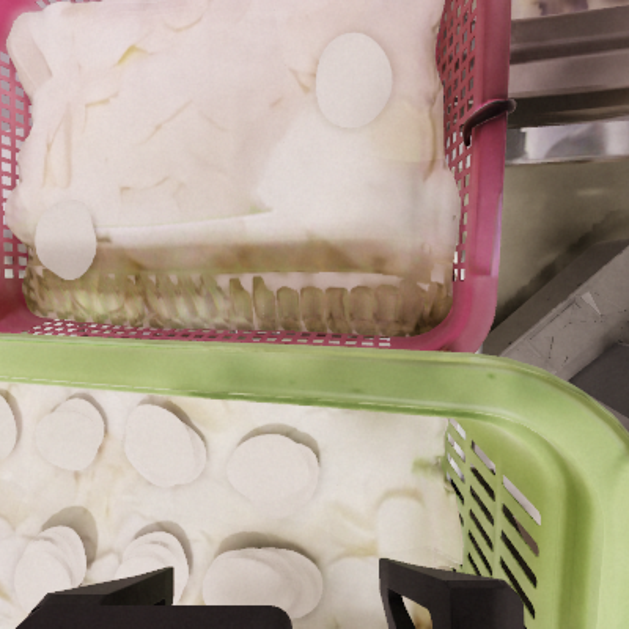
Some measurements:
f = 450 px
I need to know whether the spot at pixel (253, 543) is less than 3.5 in from the hand's fingertips.
Nope.

does the tool need to go right to center on the spot at pixel (159, 450)
Nope.

How much further along its pointing direction must the tool tip go to reach the level of the spot at pixel (159, 450)? Measure in inches.
Roughly 6.7 in ahead of the tips.

